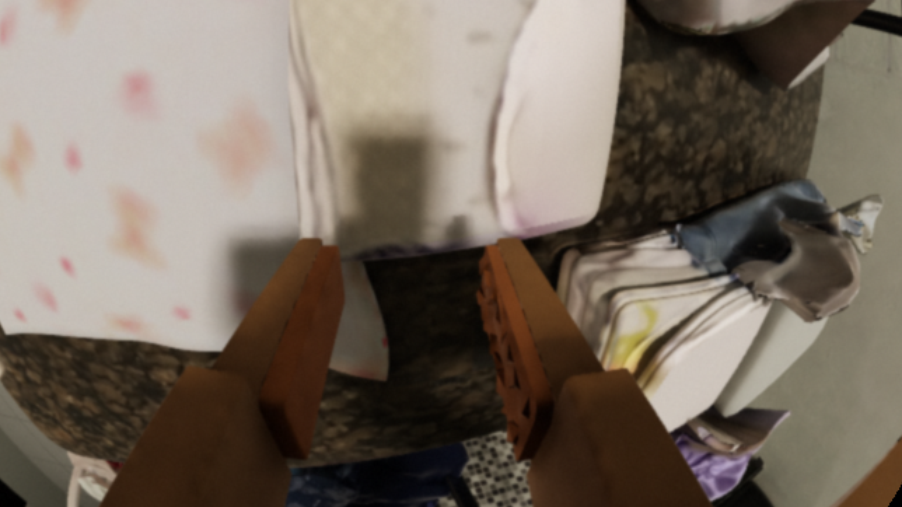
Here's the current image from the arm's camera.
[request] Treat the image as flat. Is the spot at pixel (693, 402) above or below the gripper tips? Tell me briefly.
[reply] The spot at pixel (693, 402) appears below the gripper tips in the image.
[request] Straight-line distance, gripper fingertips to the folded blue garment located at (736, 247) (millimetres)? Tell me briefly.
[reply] Estimated at 224 mm.
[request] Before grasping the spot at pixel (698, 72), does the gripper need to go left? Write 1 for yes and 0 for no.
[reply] 0
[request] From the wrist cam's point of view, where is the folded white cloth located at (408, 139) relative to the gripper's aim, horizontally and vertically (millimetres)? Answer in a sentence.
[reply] That's 1 mm to the left and 14 mm up.
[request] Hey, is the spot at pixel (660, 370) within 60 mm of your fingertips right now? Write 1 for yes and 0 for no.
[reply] 0
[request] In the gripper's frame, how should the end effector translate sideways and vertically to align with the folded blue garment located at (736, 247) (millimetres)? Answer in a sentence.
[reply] The in-plane displacement from the gripper axis to the folded blue garment located at (736, 247) amounts to 196 mm to the right and 55 mm down.
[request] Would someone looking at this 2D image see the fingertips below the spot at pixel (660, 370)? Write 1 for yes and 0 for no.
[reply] 0.
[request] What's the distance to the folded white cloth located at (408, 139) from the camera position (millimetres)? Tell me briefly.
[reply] About 103 mm from the camera.
